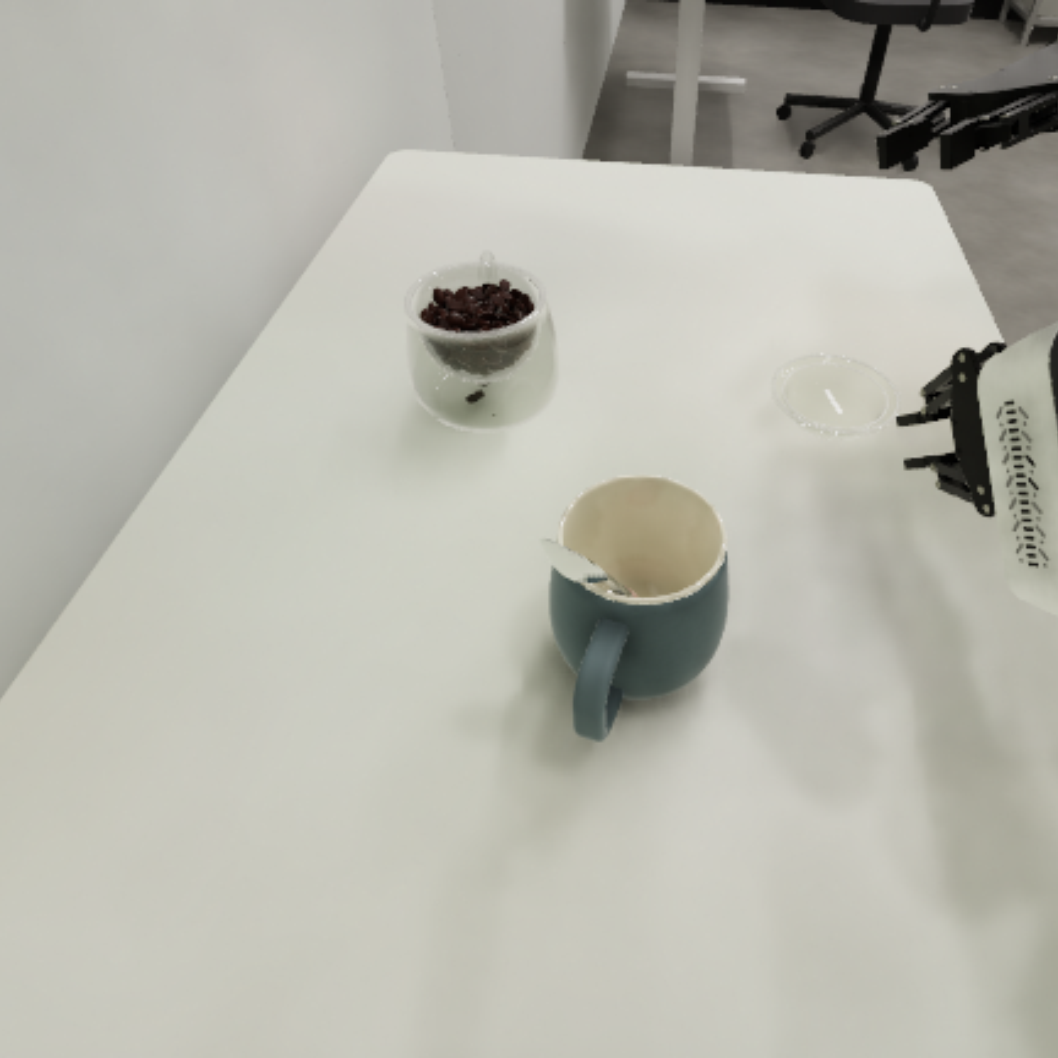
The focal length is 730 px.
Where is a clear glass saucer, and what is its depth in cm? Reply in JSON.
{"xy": [836, 397], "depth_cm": 54.6}
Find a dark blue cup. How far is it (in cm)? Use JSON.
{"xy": [672, 633], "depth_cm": 32.5}
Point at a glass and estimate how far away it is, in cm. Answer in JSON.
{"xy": [459, 366], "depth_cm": 46.0}
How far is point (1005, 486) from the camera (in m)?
0.251
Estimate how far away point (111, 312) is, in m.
0.449
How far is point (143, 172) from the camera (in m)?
0.468
